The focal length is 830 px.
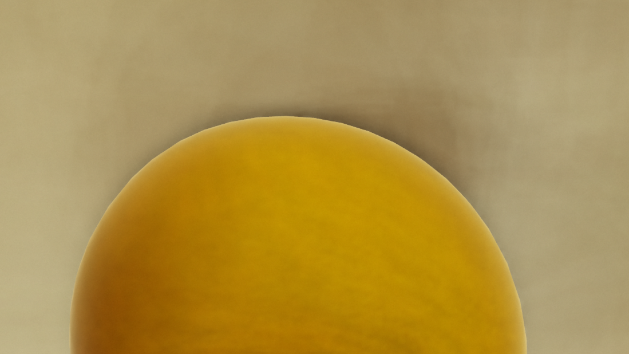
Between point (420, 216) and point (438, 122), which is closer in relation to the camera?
point (420, 216)

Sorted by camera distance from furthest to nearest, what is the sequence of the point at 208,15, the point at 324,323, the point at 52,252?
the point at 52,252 → the point at 208,15 → the point at 324,323

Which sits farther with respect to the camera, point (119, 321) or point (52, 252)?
point (52, 252)

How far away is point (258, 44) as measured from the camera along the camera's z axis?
155 mm

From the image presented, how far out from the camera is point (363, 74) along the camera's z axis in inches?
6.19

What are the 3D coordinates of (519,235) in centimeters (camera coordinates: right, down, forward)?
(4.2, 1.2, 17.1)

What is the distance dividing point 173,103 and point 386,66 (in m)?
0.042

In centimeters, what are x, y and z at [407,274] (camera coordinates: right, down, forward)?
(1.3, 1.3, 11.5)

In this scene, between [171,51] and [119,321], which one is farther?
[171,51]

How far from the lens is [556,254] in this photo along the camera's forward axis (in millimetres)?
173

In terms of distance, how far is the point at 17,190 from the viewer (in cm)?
16.8

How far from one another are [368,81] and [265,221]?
52 millimetres

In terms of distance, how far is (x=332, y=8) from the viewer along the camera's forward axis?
152mm

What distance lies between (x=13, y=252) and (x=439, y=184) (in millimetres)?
94

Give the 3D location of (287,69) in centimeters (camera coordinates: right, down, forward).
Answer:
(-0.5, -2.0, 15.7)

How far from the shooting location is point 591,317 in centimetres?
18.0

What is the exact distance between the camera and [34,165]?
166 millimetres

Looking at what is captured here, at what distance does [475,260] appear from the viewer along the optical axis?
12.4 cm

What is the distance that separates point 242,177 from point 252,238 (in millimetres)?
10

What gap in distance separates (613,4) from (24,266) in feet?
0.423

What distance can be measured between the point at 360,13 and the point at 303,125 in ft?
0.103

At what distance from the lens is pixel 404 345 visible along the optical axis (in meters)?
0.112

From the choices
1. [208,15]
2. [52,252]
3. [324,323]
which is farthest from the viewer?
[52,252]
